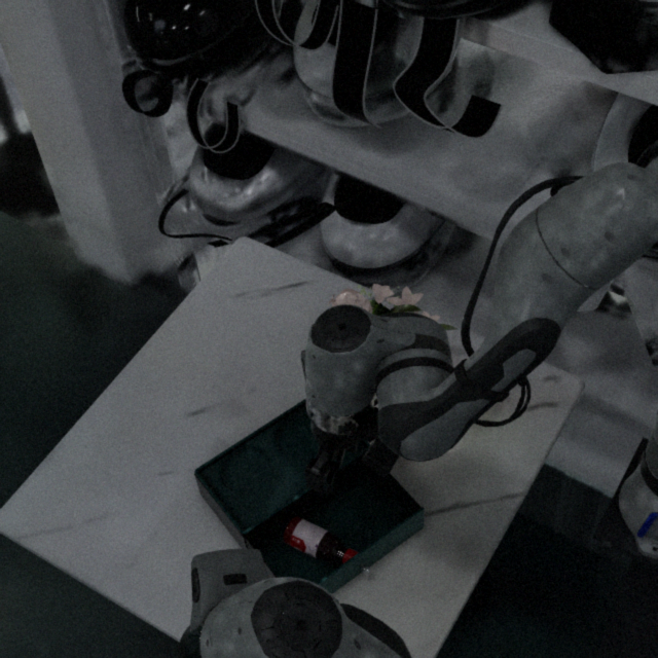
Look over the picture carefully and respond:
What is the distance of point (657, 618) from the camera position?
1.75 m

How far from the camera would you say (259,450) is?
164.0cm

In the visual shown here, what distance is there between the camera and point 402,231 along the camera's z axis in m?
2.34

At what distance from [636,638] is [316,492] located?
67.3 centimetres

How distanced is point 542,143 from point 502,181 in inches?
5.64

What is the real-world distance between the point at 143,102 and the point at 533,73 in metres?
0.91

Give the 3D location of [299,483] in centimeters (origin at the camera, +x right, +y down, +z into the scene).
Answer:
(-4.5, 23.5, 159.9)

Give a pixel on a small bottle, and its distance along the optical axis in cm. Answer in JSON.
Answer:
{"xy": [323, 547], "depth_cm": 155.7}

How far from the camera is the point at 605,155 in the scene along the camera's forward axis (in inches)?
75.31

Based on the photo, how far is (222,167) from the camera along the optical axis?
8.134ft

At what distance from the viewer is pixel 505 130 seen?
2234 millimetres

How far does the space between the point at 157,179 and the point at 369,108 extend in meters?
0.74

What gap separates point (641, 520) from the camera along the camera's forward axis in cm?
154.9

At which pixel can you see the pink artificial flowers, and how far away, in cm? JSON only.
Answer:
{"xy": [346, 299], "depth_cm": 167.6}

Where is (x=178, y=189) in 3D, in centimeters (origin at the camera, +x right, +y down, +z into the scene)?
(-39.6, -36.7, 276.9)

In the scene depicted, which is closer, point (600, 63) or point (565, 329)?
point (600, 63)

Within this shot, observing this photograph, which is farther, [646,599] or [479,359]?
[646,599]

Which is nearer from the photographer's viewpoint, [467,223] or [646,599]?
[646,599]

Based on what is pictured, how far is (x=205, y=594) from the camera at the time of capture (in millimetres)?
928
